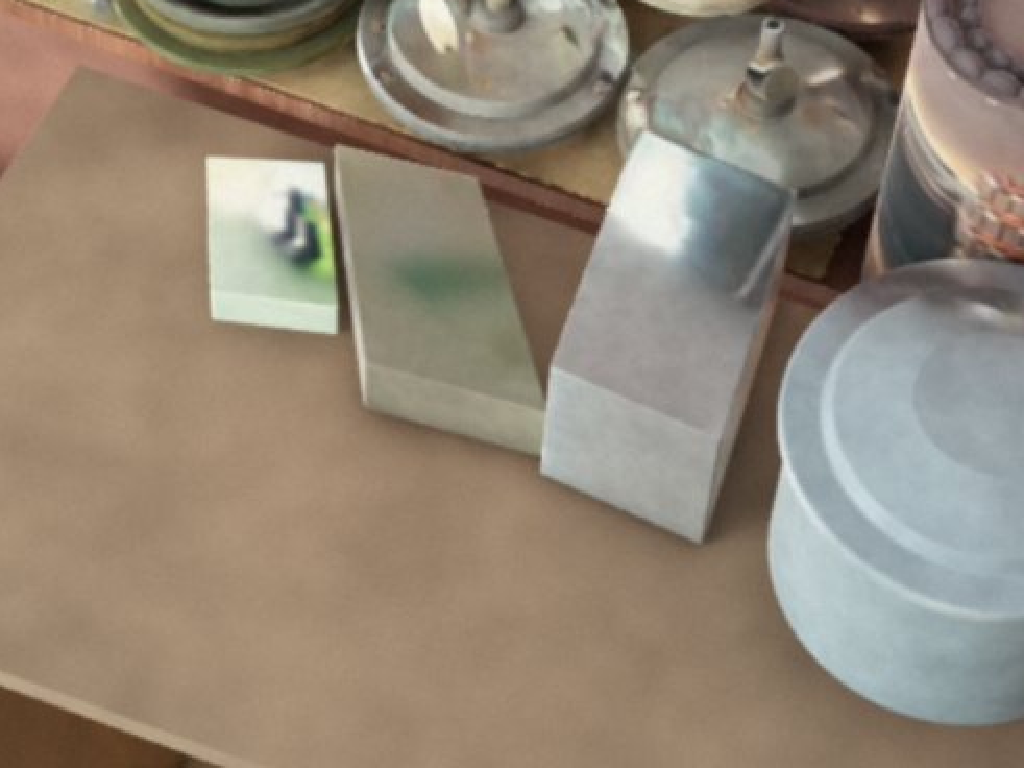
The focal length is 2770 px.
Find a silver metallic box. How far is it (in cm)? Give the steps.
Pixel: (668, 226)
Edges: (611, 504), (717, 158)
Apparent size = sqrt((717 - 611)**2 + (504 - 158)**2) = 362 px
Physical size ~ 22.9 cm
Distance = focal length * physical size / apparent size = 2770 * 22.9 / 362 = 175.2 cm
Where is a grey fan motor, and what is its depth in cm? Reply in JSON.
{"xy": [551, 38], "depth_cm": 190.2}
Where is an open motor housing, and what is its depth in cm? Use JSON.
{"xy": [215, 13], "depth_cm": 188.2}
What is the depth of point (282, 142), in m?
1.90
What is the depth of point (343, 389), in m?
1.77
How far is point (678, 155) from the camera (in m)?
1.78
